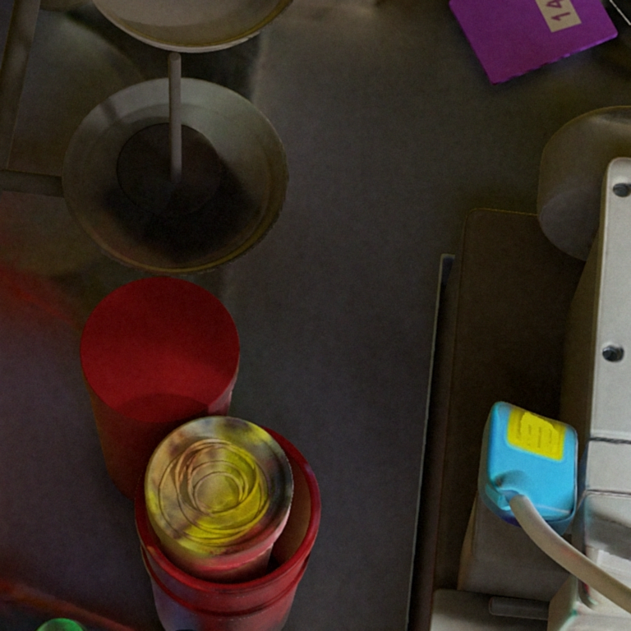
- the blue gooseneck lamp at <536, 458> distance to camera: 77.6 cm
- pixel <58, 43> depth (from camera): 107.3 cm
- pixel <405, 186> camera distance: 104.8 cm
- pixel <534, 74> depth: 108.0 cm
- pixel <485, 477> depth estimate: 77.5 cm
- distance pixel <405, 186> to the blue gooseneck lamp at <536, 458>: 29.8 cm
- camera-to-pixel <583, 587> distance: 75.9 cm
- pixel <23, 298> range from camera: 101.1 cm
